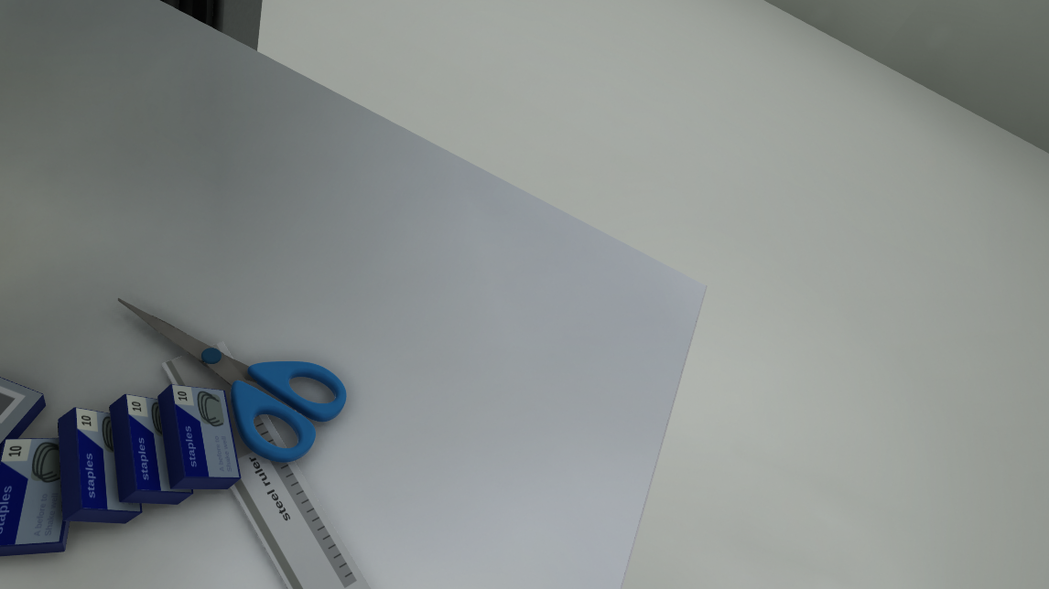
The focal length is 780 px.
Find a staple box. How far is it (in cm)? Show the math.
Pixel: (146, 465)
Opposite edges: (145, 397), (156, 503)
Span in pixels = √((156 - 145)² + (503 - 397)²) = 107 px
Physical span ≈ 5.2 cm
Depth = focal length · physical span / span in pixels = 780 · 5.2 / 107 = 37.9 cm
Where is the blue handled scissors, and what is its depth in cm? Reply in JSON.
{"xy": [242, 407], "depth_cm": 40.7}
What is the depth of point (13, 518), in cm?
33.9
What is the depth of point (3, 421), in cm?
36.0
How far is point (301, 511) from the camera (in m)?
0.395
